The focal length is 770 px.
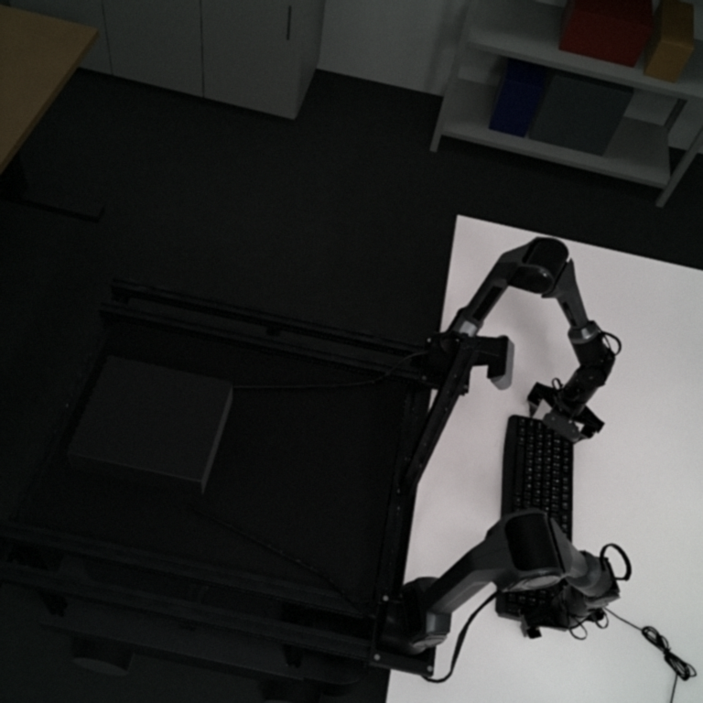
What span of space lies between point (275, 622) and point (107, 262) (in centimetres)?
176.9

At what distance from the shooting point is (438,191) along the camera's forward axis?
10.490ft

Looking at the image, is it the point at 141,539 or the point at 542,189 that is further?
the point at 542,189

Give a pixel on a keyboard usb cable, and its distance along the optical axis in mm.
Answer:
(670,656), 1438 mm

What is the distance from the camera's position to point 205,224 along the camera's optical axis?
9.602ft

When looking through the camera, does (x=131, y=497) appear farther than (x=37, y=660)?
No

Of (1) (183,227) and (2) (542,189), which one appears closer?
(1) (183,227)

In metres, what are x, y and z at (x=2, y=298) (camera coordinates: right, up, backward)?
(-1.181, 0.178, -2.616)

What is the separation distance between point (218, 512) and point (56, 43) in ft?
5.151

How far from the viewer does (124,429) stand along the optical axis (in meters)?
1.493

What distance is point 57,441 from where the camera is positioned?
154.3 centimetres

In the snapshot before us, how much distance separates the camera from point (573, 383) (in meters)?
1.545

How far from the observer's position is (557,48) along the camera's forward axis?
2966mm

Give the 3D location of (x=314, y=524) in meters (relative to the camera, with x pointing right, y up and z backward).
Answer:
(-0.072, -0.338, -1.507)

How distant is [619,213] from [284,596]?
247.1 cm

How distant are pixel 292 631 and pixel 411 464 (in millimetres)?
366

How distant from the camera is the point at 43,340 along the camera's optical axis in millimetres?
2545

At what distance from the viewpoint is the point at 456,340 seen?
1.582 meters
